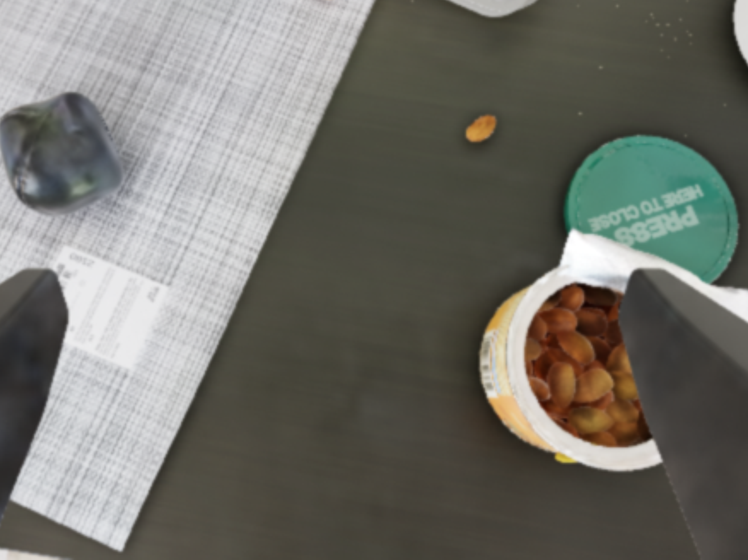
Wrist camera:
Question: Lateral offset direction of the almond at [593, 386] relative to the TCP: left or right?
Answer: right

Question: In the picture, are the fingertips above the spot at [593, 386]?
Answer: yes

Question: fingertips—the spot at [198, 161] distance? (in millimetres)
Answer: 269

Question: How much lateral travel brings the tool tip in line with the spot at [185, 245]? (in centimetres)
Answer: left 8.3

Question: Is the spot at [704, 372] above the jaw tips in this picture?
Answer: no

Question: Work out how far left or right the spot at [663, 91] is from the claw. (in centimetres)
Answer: right 17.7

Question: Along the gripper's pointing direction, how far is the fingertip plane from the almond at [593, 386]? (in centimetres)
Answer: 11.9

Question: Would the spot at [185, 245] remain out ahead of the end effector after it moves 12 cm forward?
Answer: yes

